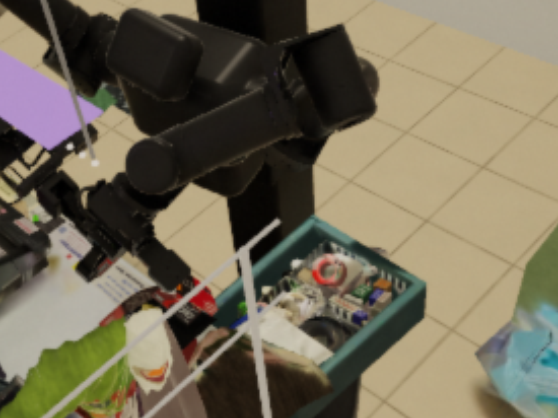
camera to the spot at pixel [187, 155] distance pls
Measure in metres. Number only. 1.08
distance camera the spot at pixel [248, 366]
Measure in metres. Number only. 1.34
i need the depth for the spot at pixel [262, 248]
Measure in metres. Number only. 1.98
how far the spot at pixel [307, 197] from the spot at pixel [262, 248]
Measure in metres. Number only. 0.16
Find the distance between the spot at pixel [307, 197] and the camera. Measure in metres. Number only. 1.97
